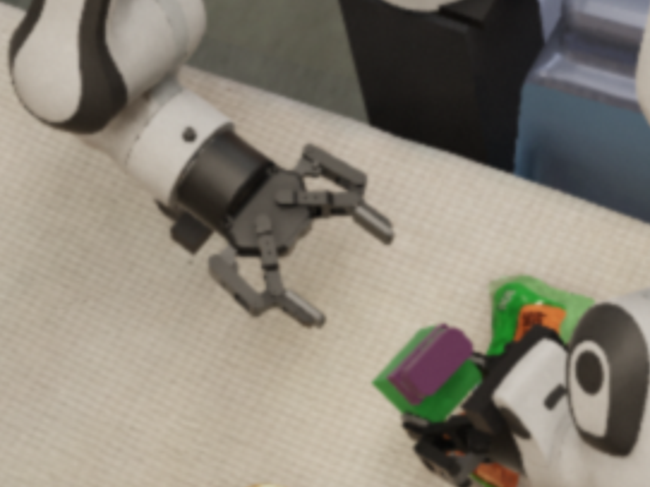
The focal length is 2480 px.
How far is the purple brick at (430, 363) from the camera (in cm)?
200.1
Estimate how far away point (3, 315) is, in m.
2.268
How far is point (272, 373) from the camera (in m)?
2.202
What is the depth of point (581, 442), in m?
1.833
